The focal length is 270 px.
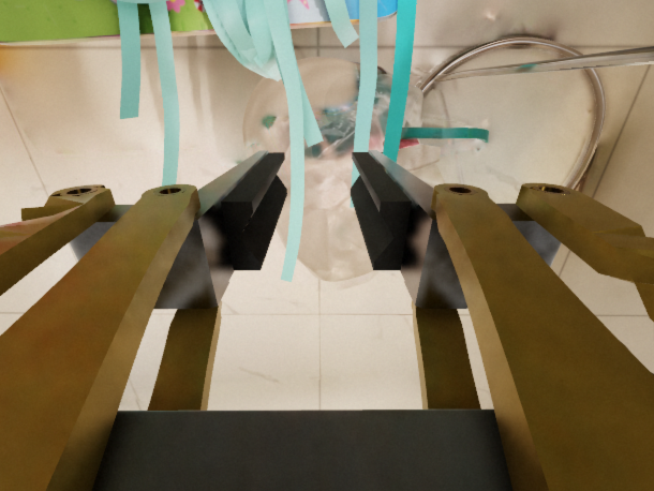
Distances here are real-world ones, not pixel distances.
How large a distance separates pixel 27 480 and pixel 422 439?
0.073ft

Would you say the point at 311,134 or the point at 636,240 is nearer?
the point at 636,240

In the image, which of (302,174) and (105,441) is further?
(302,174)

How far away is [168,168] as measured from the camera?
265 mm

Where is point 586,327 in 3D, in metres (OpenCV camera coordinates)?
(0.021, 0.006, 0.023)

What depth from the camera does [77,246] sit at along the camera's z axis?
0.054m

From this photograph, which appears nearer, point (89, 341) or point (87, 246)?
point (89, 341)

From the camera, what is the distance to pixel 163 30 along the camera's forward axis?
0.220 meters

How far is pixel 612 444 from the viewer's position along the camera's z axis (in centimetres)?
1.5

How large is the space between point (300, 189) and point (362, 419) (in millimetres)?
274

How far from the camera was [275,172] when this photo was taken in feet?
0.319

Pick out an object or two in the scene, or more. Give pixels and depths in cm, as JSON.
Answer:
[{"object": "light blue strip", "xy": [367, 26], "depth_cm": 22.7}]

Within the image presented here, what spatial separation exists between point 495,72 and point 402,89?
0.181 metres

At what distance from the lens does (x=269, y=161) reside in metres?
0.106

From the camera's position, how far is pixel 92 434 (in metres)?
0.017

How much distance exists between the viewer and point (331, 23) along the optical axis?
8.70 inches

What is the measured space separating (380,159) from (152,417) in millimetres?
103

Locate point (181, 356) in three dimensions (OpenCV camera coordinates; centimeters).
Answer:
(-2.8, 2.1, 5.2)
